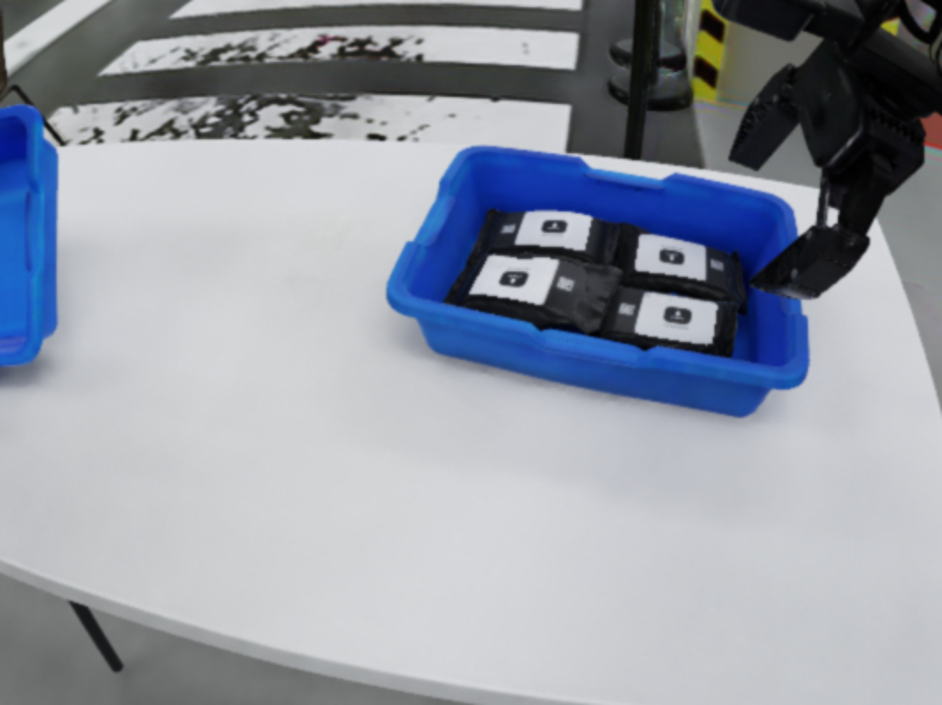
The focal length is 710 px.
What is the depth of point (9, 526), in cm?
52.1
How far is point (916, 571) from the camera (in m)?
0.40
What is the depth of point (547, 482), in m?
0.49
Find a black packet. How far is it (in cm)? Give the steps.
Position in the image: (554, 235)
Edge pixels: (478, 236), (617, 237)
Size in pixels = √((617 - 478)² + (237 - 236)²) = 139 px
True size ≈ 12.9 cm
Depth = focal length × true size / size in pixels = 710 × 12.9 / 139 = 65.9 cm
